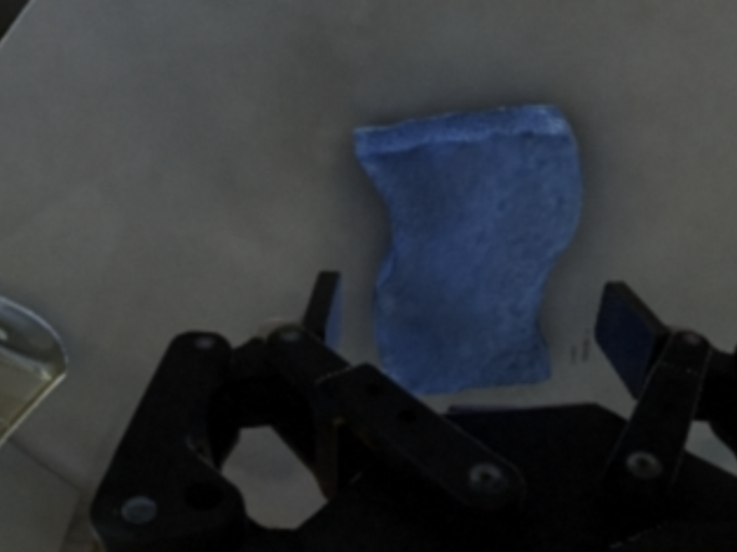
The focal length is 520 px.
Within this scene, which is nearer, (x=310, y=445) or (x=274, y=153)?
(x=310, y=445)

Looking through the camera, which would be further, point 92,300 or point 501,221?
point 92,300

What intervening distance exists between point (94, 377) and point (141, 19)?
0.614ft

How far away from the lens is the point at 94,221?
186 mm

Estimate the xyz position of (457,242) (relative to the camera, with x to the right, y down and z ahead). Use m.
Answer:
(0.028, -0.011, 0.164)

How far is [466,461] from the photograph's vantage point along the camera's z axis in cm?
7.4

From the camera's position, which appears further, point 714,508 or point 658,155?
point 658,155

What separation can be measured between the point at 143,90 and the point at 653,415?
0.550 ft

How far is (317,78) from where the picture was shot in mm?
149

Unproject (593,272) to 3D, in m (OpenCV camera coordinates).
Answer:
(0.088, 0.000, 0.191)

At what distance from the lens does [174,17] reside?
138 mm

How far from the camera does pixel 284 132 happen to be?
0.161 m

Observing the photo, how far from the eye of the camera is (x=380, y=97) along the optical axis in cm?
15.2

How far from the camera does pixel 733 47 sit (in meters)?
0.132

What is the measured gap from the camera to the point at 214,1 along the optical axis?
13.5 centimetres

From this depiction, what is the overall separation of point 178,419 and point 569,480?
0.066 metres

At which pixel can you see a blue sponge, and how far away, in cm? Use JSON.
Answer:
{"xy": [445, 309], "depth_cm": 18.1}

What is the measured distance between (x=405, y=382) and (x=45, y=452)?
0.283 metres
